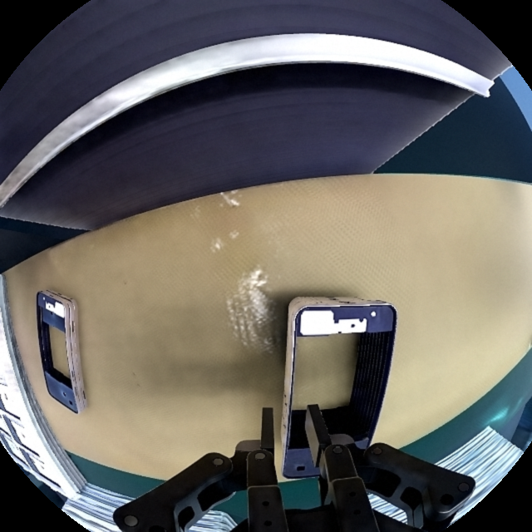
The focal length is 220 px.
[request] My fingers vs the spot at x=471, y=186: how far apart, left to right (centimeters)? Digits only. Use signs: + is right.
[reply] +28.3
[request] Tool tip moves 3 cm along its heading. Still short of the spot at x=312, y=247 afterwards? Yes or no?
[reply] yes
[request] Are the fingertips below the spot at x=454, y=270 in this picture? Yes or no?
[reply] yes
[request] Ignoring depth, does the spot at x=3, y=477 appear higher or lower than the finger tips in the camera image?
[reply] lower
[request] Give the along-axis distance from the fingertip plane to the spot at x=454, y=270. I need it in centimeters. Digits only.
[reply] 8.3
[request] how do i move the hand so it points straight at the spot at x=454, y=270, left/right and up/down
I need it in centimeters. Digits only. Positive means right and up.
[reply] +21.6, +9.3
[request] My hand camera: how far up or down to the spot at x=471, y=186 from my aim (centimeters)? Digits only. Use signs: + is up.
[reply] +21.3
